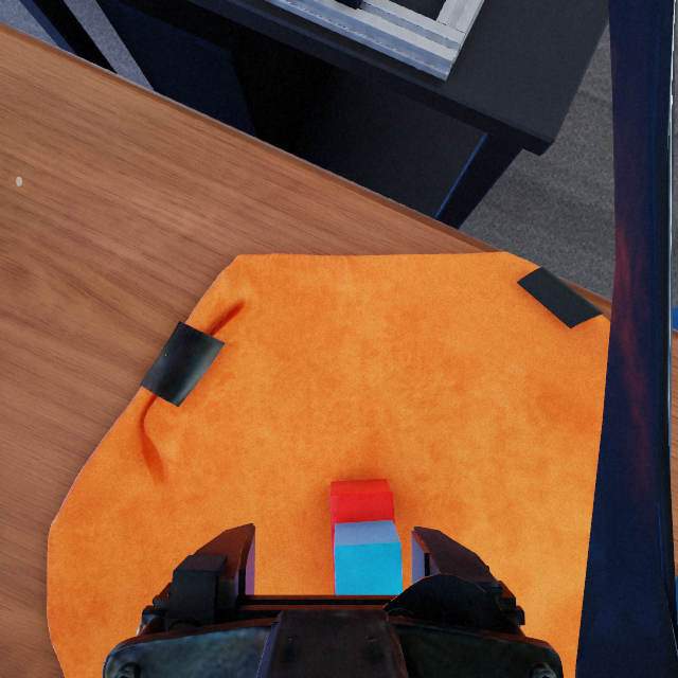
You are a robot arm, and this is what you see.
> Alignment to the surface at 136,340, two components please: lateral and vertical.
left by 10.6 cm / up by 8.6 cm
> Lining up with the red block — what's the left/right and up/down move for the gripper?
right by 0.8 cm / up by 1.1 cm
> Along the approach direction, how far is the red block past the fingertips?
about 4.6 cm
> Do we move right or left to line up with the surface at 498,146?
right
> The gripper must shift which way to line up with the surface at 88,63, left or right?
left
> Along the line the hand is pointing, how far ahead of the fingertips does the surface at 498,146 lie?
about 16.8 cm
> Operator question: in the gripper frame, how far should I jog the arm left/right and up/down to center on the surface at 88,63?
left by 14.0 cm / up by 24.3 cm
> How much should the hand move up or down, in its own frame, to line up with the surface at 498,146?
up by 24.1 cm
